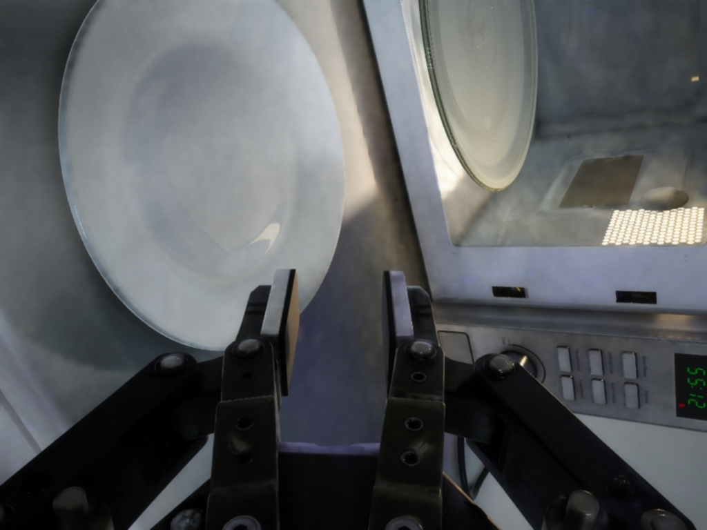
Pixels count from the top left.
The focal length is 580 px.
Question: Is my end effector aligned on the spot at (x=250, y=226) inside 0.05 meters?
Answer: No

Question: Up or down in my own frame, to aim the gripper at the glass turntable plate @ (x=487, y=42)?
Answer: up

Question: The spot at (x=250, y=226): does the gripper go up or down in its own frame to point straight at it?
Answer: down

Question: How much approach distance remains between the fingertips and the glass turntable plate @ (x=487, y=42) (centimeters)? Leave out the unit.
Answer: 36.6

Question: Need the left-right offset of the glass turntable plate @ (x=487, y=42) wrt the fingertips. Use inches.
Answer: right by 4.7

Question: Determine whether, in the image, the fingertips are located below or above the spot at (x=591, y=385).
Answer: Above

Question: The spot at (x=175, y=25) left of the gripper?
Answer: Yes

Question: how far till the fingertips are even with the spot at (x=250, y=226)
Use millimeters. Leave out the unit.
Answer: 128

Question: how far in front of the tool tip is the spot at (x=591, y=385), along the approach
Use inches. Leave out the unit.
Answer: 6.6

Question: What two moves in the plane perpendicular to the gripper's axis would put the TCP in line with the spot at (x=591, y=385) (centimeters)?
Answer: right by 17.9, down by 18.6

